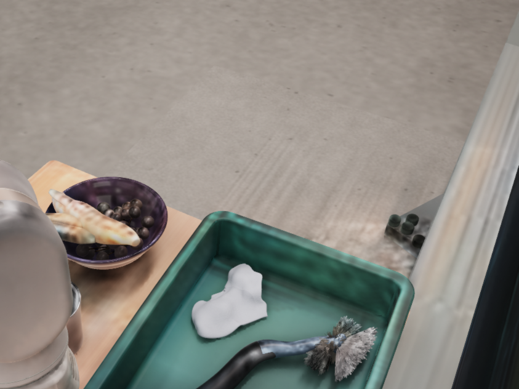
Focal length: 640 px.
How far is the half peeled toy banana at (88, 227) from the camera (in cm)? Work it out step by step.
True span ≈ 4.6 cm
Edges: (82, 243), (97, 210)
Apparent span = √((97 - 82)² + (243 - 210)²) = 36 px
Distance = focal length · true span / apparent span = 640 · 4.6 / 36 = 81.8 cm
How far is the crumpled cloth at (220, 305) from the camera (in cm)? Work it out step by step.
True span ≈ 9.8 cm
Edges: (192, 319), (261, 286)
Apparent span = √((261 - 192)² + (319 - 286)²) = 76 px
Distance = focal length · true span / apparent span = 640 · 9.8 / 76 = 82.5 cm
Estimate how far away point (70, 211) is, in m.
0.820
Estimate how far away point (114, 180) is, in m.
0.905
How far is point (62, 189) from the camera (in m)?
0.980
